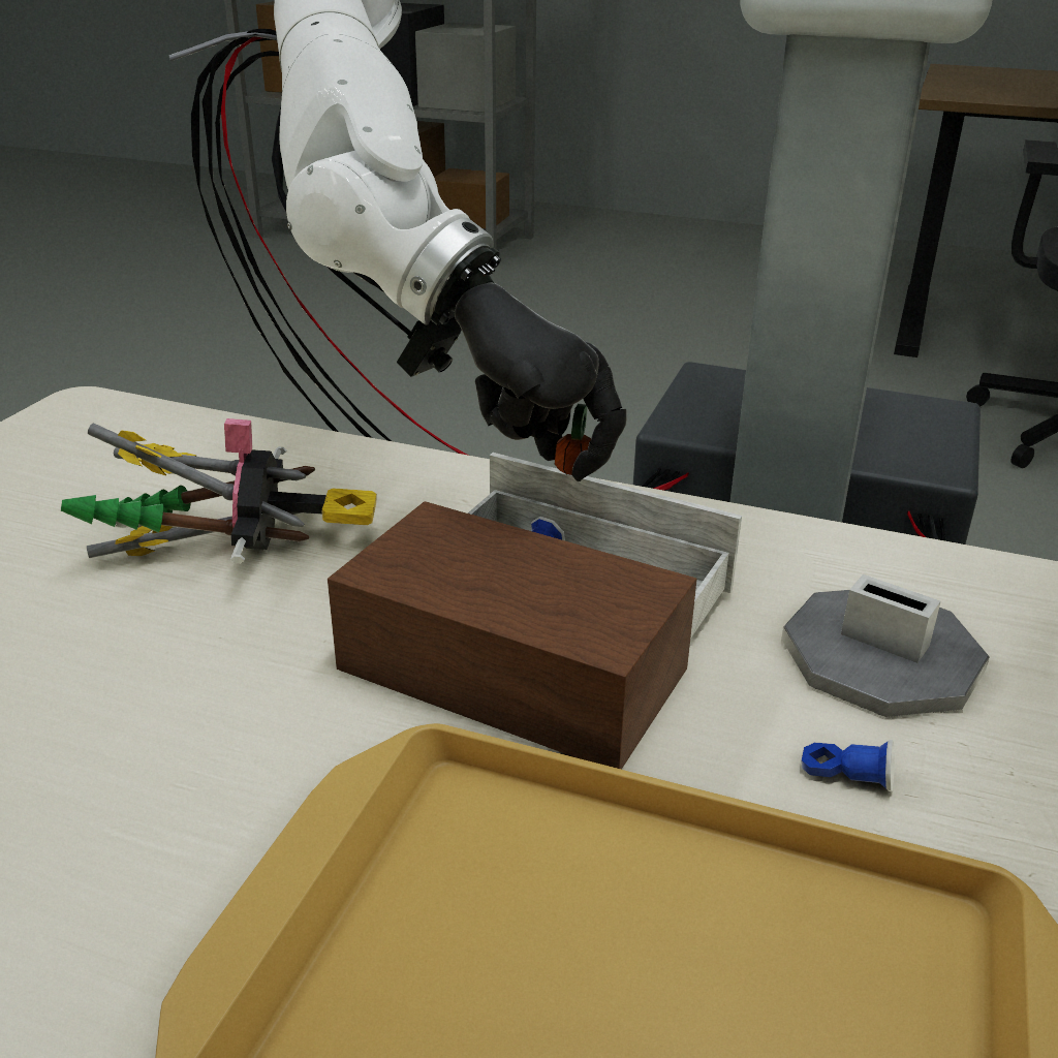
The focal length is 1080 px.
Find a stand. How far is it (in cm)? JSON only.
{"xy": [878, 673], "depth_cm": 76.5}
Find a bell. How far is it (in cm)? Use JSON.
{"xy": [851, 761], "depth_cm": 68.2}
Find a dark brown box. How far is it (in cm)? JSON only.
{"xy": [521, 632], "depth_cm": 69.2}
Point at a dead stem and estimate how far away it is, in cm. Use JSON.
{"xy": [159, 453], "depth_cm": 88.6}
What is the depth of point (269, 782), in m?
0.69
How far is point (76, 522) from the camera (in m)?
0.96
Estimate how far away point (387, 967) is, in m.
0.57
